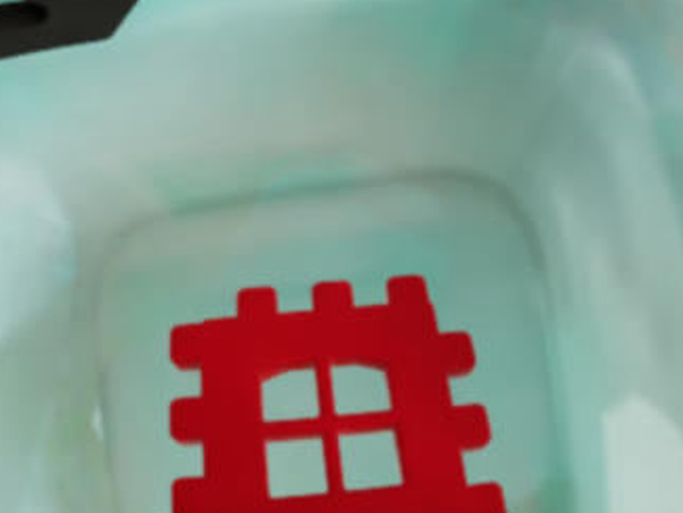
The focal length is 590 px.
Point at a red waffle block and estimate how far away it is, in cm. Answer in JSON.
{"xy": [242, 362], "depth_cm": 10.1}
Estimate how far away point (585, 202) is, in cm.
14.2
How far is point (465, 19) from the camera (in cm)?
10.8
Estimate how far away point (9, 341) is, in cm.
14.0
